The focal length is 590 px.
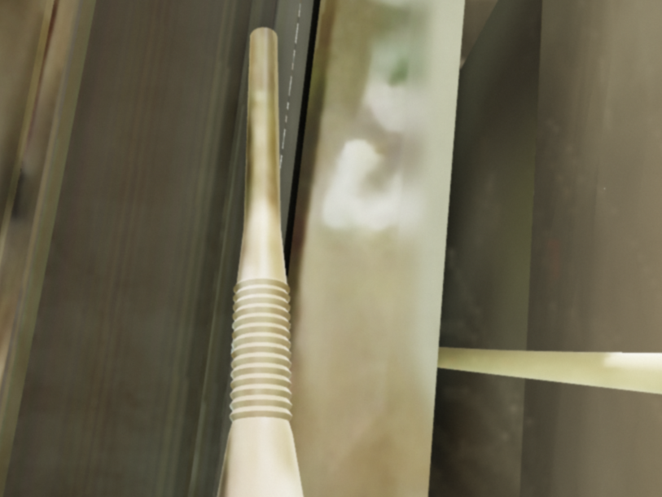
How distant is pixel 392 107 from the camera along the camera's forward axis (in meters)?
0.160

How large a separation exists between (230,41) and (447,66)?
59mm

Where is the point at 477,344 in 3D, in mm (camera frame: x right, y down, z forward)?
(80, 53, 336)

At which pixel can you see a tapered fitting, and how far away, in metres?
(265, 455), 0.090 metres

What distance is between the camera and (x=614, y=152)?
203 mm

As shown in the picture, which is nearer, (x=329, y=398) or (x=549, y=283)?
(x=329, y=398)

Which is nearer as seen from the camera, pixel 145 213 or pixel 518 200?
pixel 145 213

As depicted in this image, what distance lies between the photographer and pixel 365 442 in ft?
0.482

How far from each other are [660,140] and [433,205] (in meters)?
0.073

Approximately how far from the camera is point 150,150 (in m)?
0.150

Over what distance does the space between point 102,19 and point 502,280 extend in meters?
0.224

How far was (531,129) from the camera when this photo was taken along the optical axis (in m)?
0.287

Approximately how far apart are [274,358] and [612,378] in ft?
0.227

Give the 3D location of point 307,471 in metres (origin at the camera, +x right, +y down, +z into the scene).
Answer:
(-0.006, 0.055, 0.147)

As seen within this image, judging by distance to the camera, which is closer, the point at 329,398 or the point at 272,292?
the point at 272,292

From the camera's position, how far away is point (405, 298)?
0.152 metres

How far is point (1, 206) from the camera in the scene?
0.505ft

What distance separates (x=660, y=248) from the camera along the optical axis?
0.170 meters
